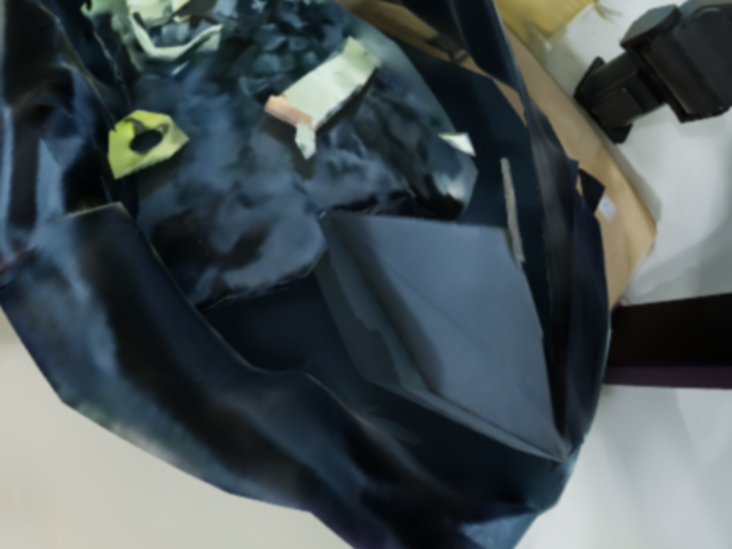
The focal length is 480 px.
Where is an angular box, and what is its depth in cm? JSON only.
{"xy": [390, 291], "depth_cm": 16.0}
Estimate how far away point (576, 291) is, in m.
0.23
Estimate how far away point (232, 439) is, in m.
0.12
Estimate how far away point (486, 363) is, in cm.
17.1
